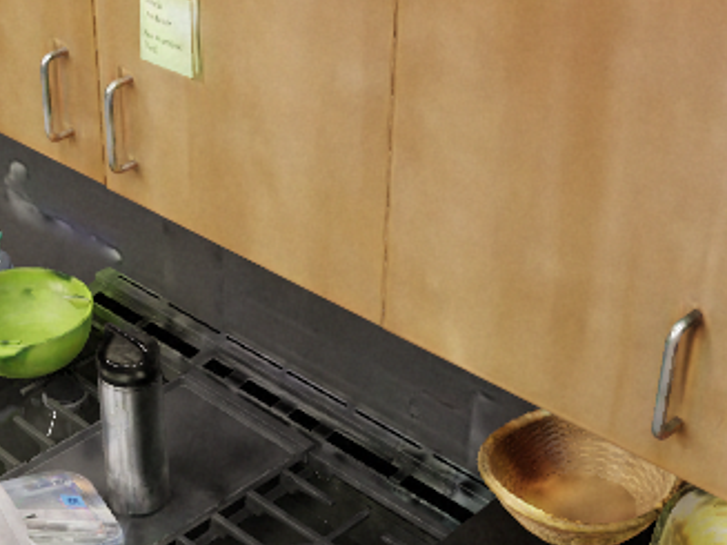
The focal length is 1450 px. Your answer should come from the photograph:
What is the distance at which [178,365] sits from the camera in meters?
1.991

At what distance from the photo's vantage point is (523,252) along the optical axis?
1.215 meters

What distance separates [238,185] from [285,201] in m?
0.063

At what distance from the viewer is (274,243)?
1.424 metres

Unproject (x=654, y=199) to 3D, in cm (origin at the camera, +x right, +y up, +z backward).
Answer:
(20.5, 5.4, -111.2)

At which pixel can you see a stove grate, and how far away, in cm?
(323,463), 183.3 cm

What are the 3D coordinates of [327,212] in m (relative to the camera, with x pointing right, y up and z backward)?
(-0.034, 0.055, -1.355)

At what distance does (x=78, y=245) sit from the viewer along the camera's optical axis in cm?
221.8

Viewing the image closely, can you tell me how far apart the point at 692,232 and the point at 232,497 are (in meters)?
0.823

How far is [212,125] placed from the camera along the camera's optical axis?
141.9cm

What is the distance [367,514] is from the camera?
5.747 feet

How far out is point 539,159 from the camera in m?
1.167

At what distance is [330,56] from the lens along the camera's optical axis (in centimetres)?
127.5

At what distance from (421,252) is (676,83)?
304mm
